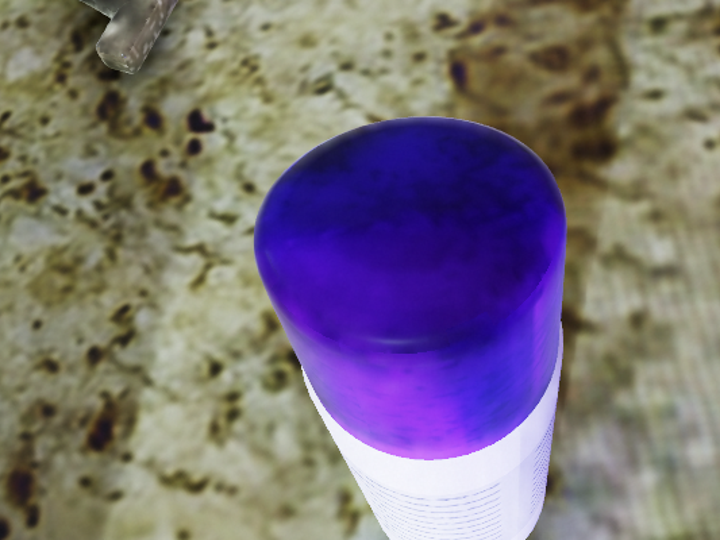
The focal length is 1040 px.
Query: Compare the depth of the surface at (x=624, y=355) and the surface at (x=470, y=388). Which is farther?
Result: the surface at (x=624, y=355)
Query: Depth estimate for the surface at (x=401, y=305), please. Answer in m. Roughly is fine.
Result: 0.10 metres
Query: Roughly how far is the surface at (x=624, y=355) from the surface at (x=459, y=211) in the actual scene in m? Roughly is fine.
Result: 0.12 metres
Query: How far is the surface at (x=327, y=525) beyond the surface at (x=524, y=220) as seen from the camera in m? Roughly is fine.
Result: 0.11 metres
Query: I need the actual distance from the surface at (x=373, y=405) to the surface at (x=401, y=305), not the on-screen one. Answer in m. Roughly is fine.
Result: 0.02 metres
Query: what is distance of the surface at (x=459, y=211) to the camera
Answer in m. Roughly is fine.
Result: 0.10 metres
